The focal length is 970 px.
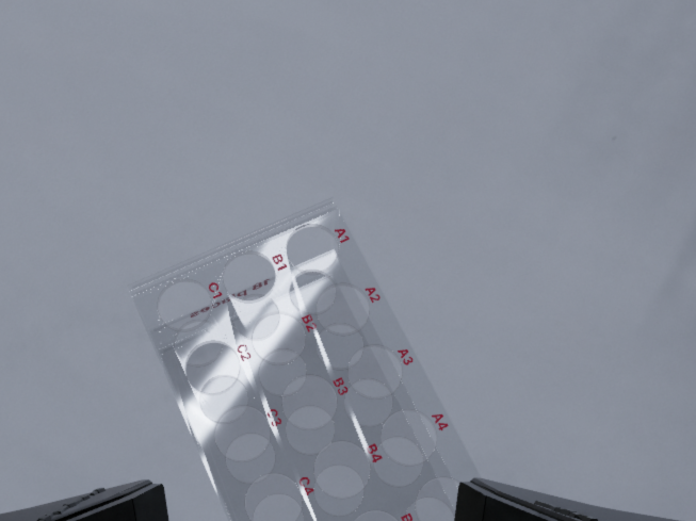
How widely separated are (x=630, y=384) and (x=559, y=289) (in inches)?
1.88

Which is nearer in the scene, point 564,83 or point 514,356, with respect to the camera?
point 514,356

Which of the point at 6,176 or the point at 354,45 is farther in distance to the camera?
the point at 354,45

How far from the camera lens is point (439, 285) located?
0.405 metres

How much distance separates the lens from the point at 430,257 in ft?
1.345

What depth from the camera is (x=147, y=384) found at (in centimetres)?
38.5

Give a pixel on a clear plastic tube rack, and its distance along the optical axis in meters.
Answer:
(351, 425), 0.308 meters

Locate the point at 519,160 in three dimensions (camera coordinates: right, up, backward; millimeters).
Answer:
(75, 44, -429)

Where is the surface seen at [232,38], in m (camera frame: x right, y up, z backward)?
(-0.053, 0.102, -0.446)

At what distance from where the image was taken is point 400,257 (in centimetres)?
41.0

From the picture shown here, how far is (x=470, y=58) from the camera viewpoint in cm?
44.7

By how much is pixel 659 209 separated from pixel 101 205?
0.240m

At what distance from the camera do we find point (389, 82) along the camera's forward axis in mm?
441

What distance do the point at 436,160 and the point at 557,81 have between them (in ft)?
0.230

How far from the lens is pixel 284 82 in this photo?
439 millimetres

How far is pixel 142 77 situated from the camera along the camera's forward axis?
437 mm

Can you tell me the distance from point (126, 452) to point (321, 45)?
0.202 m

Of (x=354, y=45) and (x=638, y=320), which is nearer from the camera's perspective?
(x=638, y=320)
